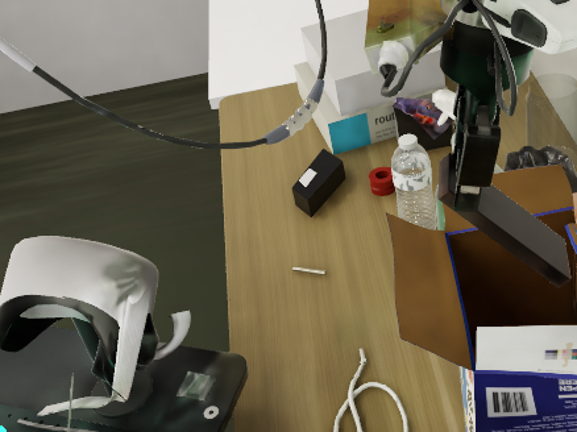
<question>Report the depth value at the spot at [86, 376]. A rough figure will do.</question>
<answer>Around 1.20 m.</answer>
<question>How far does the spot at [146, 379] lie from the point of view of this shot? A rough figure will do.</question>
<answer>Around 1.16 m.</answer>
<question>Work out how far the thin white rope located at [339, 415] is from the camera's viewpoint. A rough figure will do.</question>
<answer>Around 1.17 m.</answer>
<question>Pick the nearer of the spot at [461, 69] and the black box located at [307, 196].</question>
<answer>The spot at [461, 69].</answer>
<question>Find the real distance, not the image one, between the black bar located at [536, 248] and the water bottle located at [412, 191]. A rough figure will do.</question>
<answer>Around 0.56 m.</answer>
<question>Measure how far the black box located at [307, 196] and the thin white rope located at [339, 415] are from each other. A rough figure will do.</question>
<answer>Around 0.45 m.</answer>
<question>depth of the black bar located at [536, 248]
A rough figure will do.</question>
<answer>Around 0.80 m.</answer>
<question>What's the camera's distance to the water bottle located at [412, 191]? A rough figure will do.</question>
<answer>Around 1.36 m.</answer>
